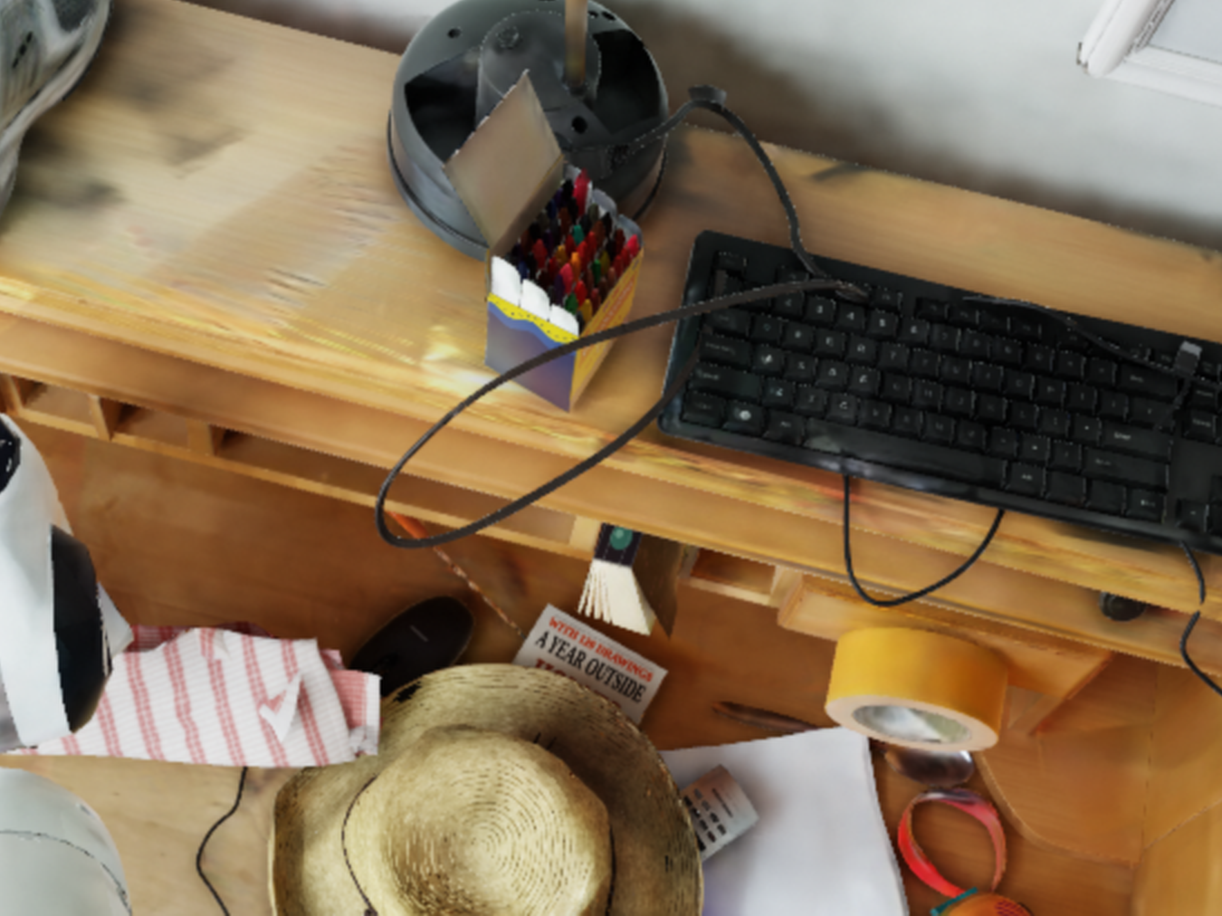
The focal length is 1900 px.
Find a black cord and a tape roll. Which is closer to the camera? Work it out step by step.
Black cord: at (644, 423), depth ≈ 106.8 cm
Tape roll: at (912, 682), depth ≈ 124.8 cm
Compare the depths: 106.8 < 124.8
Closer: black cord
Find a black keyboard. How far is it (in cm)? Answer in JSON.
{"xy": [1165, 405], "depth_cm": 110.2}
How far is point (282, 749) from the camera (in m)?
1.357
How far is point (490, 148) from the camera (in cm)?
96.7
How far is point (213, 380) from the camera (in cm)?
112.4
